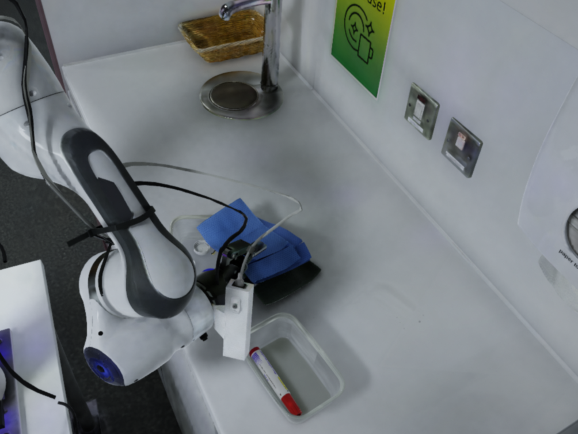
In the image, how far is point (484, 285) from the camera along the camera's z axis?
109.5cm

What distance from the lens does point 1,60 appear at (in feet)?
2.182

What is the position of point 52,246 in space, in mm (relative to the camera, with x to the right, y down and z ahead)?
(-937, 116, 2256)

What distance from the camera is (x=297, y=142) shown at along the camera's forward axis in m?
1.363

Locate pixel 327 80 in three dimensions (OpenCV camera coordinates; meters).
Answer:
(0.097, -0.344, 1.434)

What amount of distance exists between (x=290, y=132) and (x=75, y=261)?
1231mm

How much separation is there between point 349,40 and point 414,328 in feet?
2.161

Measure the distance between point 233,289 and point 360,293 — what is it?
338mm

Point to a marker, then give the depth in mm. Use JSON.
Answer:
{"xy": [257, 354], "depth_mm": 943}

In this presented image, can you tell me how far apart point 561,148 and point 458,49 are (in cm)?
35.9

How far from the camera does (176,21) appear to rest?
1601 mm

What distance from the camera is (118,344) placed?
2.425 ft

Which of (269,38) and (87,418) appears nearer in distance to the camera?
(269,38)

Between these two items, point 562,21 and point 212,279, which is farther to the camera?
point 212,279

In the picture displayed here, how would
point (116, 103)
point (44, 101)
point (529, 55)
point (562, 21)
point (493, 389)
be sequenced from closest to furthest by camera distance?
point (562, 21) < point (44, 101) < point (529, 55) < point (493, 389) < point (116, 103)

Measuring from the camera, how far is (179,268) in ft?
2.329

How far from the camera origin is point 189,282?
719 mm

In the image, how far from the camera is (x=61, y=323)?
6.624ft
